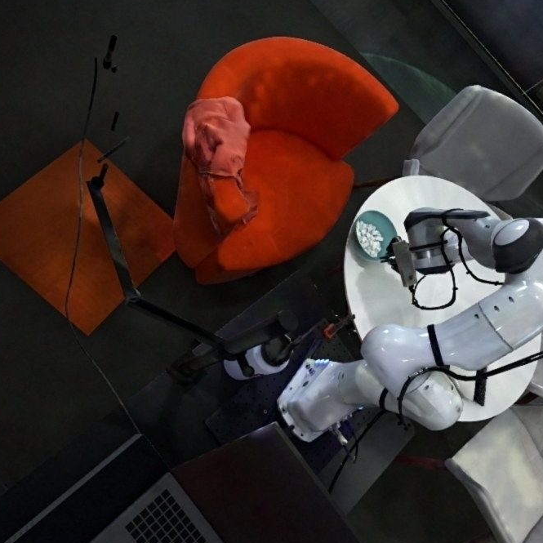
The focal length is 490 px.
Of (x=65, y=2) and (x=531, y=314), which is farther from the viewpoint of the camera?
(x=65, y=2)

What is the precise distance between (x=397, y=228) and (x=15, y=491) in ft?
4.543

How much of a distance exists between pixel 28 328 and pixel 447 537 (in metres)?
2.128

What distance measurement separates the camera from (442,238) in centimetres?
129.6

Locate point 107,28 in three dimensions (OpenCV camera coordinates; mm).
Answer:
(-777, -1147, 2367)

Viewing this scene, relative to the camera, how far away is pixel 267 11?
9.334 ft

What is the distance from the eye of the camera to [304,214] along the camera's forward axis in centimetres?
199.7

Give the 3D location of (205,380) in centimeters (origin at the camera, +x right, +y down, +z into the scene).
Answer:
(-16.6, 27.3, 122.3)

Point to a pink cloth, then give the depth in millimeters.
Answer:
(210, 128), 1428 millimeters

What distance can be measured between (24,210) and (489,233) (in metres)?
1.704

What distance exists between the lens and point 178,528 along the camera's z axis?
1.001 meters

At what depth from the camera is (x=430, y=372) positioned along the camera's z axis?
0.974 metres

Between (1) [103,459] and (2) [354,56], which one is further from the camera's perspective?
(2) [354,56]

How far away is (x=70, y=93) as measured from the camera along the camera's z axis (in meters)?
2.190

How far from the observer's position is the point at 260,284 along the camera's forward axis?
2.313m

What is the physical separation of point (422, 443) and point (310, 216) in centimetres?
130.8

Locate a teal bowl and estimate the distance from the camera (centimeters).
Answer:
(372, 216), 167.5 centimeters

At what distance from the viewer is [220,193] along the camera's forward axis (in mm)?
1476

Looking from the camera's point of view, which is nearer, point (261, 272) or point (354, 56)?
point (261, 272)

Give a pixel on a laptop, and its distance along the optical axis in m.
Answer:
(260, 492), 0.941 m
